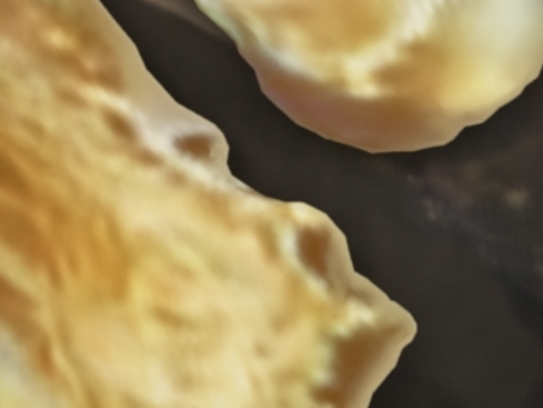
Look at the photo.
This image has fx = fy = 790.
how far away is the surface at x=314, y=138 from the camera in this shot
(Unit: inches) The depth is 7.6 inches.
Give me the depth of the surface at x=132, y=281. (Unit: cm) 16.3 centimeters from the camera.
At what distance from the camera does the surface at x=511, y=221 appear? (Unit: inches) Approximately 7.6 inches.
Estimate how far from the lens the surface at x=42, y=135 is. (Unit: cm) Estimated at 16.0 centimeters.
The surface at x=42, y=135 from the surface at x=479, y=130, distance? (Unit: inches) It's about 4.0 inches.
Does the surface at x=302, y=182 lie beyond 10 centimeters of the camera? Yes
